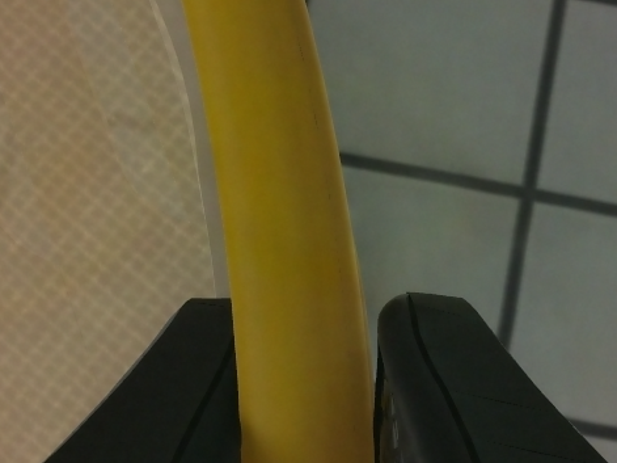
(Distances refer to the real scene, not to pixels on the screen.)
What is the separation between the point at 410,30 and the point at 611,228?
51 millimetres

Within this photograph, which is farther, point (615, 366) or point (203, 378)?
point (615, 366)

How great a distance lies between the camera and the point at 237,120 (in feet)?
0.194

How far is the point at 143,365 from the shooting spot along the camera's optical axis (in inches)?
2.48

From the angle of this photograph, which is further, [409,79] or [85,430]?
[409,79]

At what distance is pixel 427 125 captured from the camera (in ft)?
0.637

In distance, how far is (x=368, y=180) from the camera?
193 mm

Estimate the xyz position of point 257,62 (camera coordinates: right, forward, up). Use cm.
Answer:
(-0.3, 6.0, 1.0)

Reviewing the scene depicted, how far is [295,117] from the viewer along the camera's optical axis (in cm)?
6.1

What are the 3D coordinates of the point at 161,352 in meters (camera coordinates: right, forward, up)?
(-0.009, 0.065, -0.007)

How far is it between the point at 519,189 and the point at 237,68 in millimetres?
139

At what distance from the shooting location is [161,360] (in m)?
0.064

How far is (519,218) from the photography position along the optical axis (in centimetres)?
19.1

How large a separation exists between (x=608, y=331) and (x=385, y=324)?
5.24 inches

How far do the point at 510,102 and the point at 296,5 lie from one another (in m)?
0.135

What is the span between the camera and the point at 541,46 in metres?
0.196
